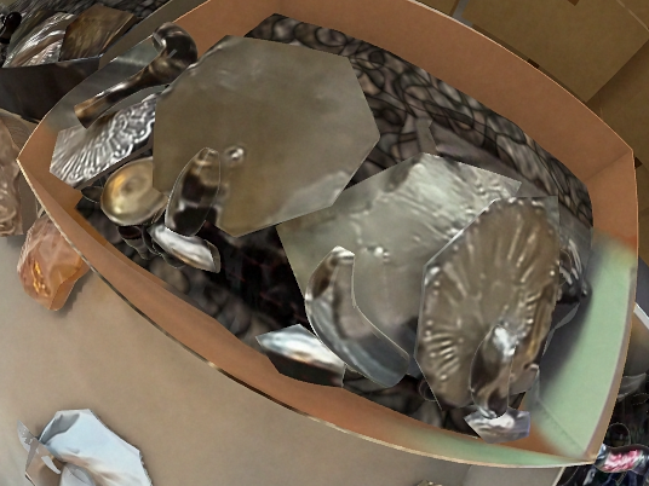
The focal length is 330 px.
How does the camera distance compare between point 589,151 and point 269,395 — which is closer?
point 269,395

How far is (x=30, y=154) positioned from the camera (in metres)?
0.129

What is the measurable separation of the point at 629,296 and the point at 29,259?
42.0cm

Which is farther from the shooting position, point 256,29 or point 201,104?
point 256,29

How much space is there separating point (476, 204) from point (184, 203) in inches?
5.31

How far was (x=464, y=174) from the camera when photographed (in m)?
0.154

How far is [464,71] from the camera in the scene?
224 millimetres

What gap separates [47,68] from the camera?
0.140 m

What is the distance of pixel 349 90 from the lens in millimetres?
127

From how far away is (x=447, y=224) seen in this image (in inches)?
5.91

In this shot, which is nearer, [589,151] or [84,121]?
[84,121]

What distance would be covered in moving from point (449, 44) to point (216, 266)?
0.756 ft

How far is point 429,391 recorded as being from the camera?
132 millimetres

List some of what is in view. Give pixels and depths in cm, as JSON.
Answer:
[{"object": "grey ridged ornament", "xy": [509, 259], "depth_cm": 12.2}, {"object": "crumpled white sheet", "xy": [67, 458], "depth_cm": 14.4}]

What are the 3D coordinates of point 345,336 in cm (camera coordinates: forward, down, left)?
(11.6, 3.4, -0.8)

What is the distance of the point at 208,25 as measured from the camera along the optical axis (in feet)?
0.609

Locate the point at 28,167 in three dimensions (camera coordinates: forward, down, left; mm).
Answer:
(130, -47, 170)

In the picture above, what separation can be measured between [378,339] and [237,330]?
0.256ft
